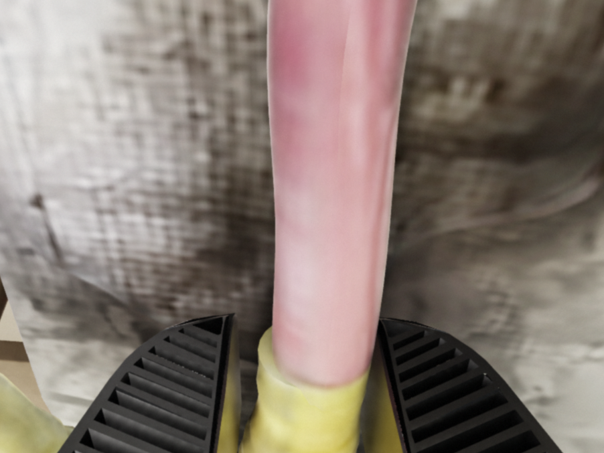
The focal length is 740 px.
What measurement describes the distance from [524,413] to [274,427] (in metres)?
0.036

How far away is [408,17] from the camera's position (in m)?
0.071

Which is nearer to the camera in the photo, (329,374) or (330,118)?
(330,118)

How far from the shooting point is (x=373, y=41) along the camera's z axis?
7.0 centimetres

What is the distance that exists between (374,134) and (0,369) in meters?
0.652

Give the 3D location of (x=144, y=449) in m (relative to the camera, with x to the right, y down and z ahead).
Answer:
(-0.019, 0.028, 0.090)

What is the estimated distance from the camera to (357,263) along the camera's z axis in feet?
0.288

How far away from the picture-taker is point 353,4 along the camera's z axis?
0.219 feet

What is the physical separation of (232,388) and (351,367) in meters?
0.019

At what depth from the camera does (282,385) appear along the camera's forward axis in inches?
4.11

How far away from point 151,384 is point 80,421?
1.0cm

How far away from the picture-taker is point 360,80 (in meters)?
0.072

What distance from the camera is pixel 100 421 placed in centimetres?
9.5

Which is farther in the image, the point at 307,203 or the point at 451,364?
the point at 451,364

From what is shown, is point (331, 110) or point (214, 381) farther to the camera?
point (214, 381)

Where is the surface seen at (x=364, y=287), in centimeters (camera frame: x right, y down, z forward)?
(0.8, 0.7, 9.1)

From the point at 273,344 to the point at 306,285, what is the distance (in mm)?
18

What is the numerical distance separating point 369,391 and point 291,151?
5.1 centimetres

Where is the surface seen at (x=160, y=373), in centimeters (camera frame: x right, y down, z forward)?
(-2.0, 2.0, 10.1)

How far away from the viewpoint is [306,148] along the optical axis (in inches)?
3.04

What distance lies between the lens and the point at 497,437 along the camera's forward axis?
9.4 centimetres
